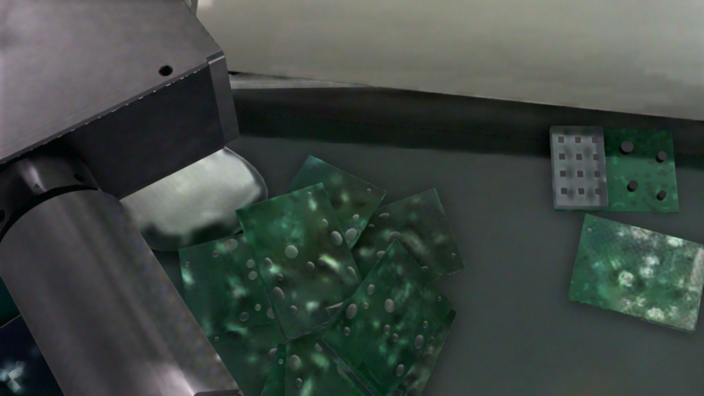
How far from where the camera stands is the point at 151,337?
0.323m

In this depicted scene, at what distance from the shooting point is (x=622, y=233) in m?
0.746

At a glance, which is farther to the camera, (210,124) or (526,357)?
(526,357)

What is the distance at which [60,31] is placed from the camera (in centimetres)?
38.9

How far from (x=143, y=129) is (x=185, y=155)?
2.5 centimetres

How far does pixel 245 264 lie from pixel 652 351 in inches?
9.97

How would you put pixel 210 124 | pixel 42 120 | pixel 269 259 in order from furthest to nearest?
pixel 269 259
pixel 210 124
pixel 42 120

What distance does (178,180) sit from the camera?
73.4cm

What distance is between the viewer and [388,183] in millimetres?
761

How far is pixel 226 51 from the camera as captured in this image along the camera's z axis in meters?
0.759

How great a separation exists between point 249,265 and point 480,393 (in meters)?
0.158

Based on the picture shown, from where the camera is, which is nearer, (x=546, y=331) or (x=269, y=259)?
(x=269, y=259)

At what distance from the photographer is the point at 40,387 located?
706mm

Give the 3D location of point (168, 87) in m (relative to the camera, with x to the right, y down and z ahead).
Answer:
(-0.058, -0.035, 0.377)

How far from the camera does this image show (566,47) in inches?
30.41

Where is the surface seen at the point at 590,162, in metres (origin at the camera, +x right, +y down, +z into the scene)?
(0.151, -0.022, 0.760)

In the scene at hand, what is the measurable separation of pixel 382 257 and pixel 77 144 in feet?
1.120
